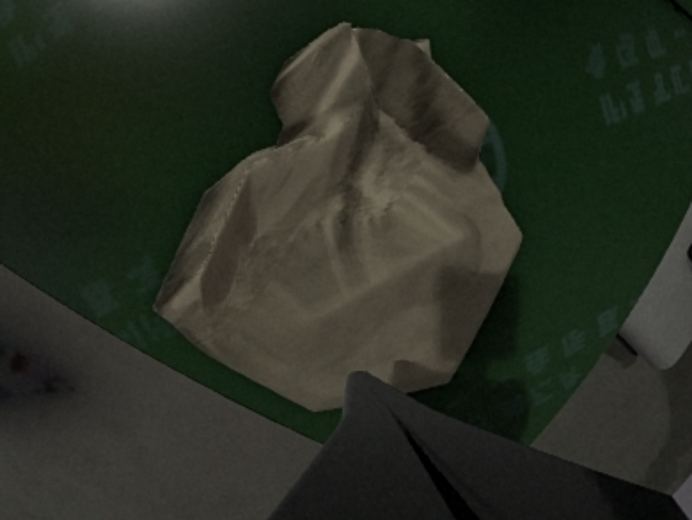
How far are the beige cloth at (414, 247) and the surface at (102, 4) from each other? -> 7.2 inches.
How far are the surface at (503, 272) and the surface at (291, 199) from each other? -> 4.4 inches.
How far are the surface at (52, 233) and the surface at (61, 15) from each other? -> 4.3 inches.
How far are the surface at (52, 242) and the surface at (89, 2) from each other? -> 4.8 inches.
